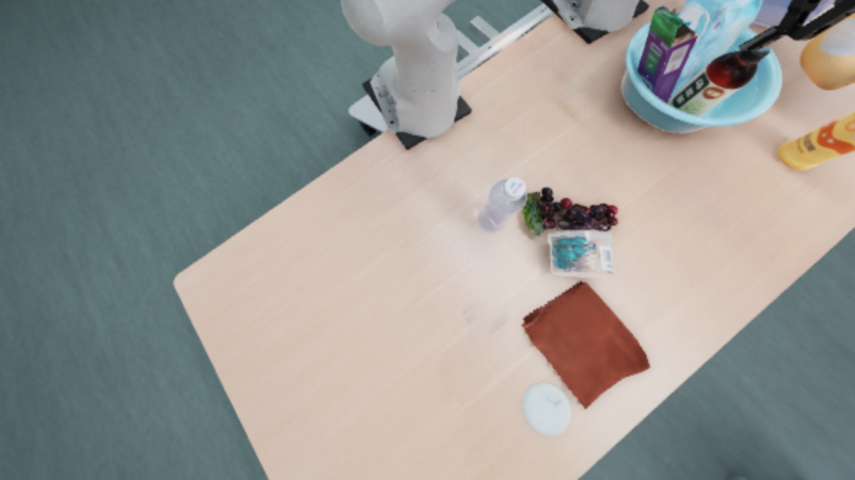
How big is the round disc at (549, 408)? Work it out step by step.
Actual size ≈ 7.7 cm
Edge pixels: (523, 408), (570, 408)
Size in the image = 570 - 523 = 47 px
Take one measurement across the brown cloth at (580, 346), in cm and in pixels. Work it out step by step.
Actual size ≈ 14.8 cm
Edge pixels: (553, 369), (618, 317)
Size in the image = √((618 - 553)² + (369 - 317)²) = 83 px
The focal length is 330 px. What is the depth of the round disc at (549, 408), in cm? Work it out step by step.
Distance = focal length × actual size / size in the image = 330 × 7.7 / 47 = 54.1 cm
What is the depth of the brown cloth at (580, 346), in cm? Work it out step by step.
Distance = focal length × actual size / size in the image = 330 × 14.8 / 83 = 58.8 cm
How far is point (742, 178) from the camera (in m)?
0.655
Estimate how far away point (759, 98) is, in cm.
62.1
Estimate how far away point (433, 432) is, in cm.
57.0
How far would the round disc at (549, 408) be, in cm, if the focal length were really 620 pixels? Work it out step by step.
Distance = focal length × actual size / size in the image = 620 × 7.7 / 47 = 101.6 cm
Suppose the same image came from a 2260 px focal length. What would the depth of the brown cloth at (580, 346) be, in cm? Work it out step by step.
Distance = focal length × actual size / size in the image = 2260 × 14.8 / 83 = 403.0 cm
